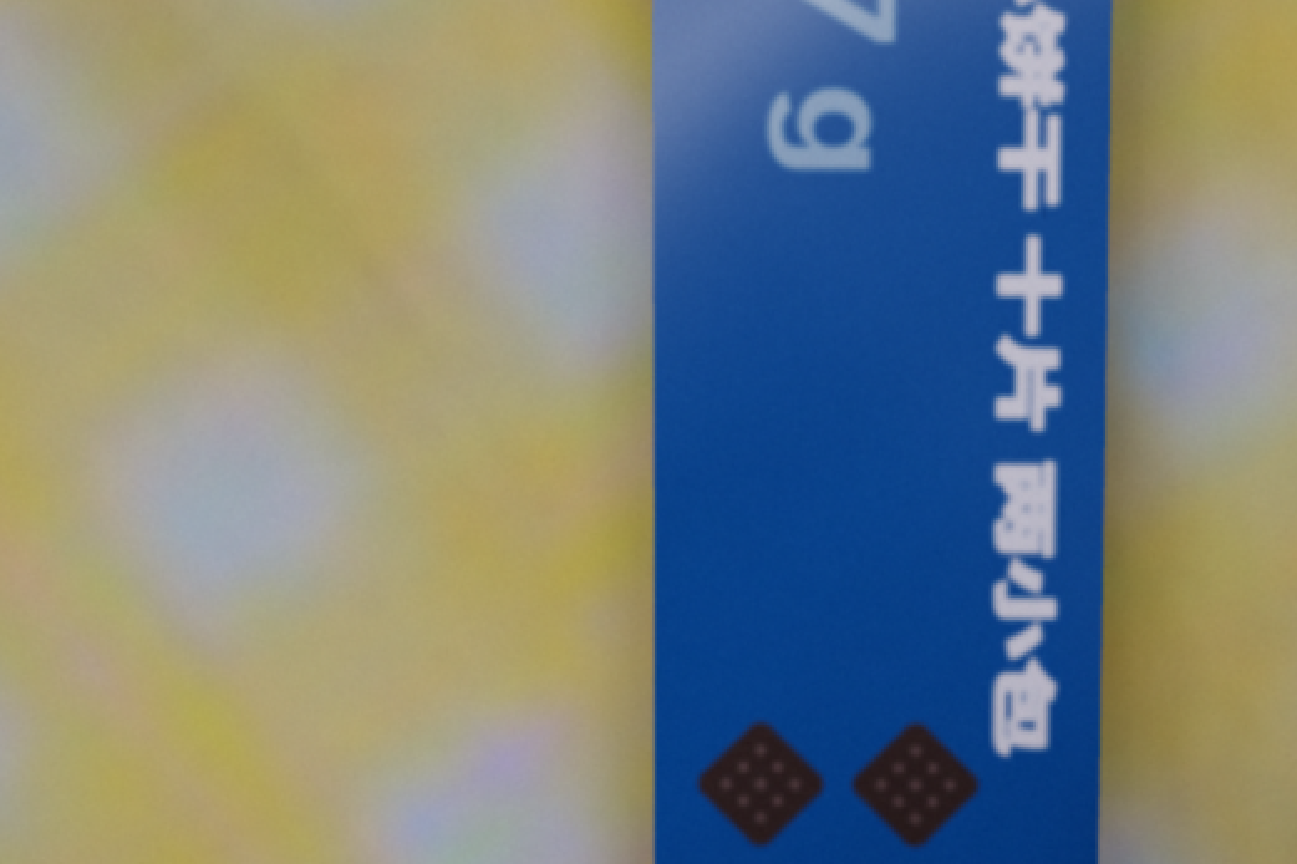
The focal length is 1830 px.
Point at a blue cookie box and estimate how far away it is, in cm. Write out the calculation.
Location: (967, 277)
Edges: (654, 306), (1107, 306)
Size in the image = 1107 − 654 = 453 px
Actual size ≈ 4.6 cm
Distance = focal length × actual size / size in the image = 1830 × 4.6 / 453 = 18.6 cm
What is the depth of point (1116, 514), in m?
0.23
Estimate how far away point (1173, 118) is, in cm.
23.0
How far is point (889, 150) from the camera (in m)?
0.18
